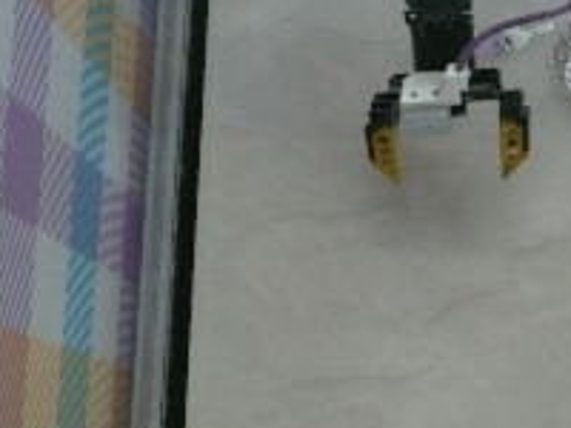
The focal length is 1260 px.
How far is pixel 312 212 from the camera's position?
49.44 inches

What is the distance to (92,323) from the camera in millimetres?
1189

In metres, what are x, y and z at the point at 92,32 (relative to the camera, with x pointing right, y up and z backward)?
(-0.177, 0.166, -1.176)

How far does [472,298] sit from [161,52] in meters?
0.430

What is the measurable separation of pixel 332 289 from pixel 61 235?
28.5 centimetres

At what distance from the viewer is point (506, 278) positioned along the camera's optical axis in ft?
3.994

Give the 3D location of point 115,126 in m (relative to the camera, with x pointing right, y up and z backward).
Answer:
(-0.167, 0.085, -1.257)

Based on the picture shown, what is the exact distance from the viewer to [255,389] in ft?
4.025

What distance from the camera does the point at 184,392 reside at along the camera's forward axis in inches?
78.89

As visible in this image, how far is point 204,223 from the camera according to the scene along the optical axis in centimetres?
126.8

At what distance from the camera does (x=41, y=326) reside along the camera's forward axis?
1.042m

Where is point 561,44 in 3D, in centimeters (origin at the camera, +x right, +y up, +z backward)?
(27.6, 17.0, -125.8)

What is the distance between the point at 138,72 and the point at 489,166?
1.258 ft

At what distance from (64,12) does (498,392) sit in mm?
531

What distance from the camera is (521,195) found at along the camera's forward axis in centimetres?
123.2

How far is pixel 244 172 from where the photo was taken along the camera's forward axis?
1.273 metres
